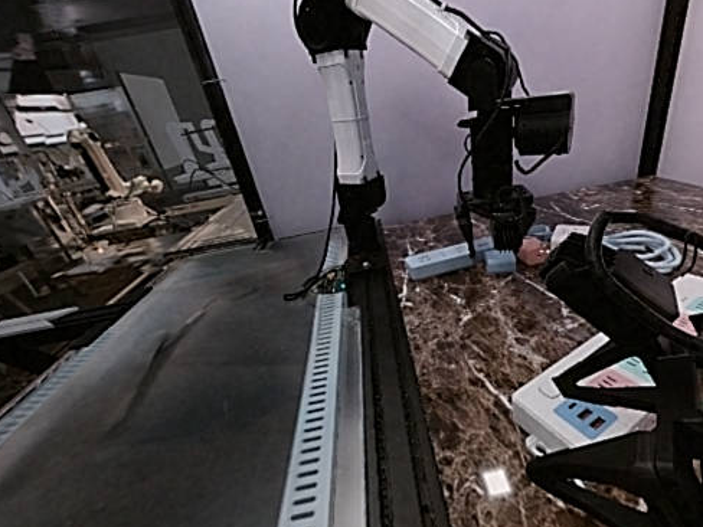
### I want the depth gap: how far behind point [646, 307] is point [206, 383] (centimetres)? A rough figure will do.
32 centimeters

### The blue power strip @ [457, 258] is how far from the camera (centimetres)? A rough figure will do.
53 centimeters

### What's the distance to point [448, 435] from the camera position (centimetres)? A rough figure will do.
28 centimeters

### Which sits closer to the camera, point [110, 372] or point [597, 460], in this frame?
Point [597, 460]

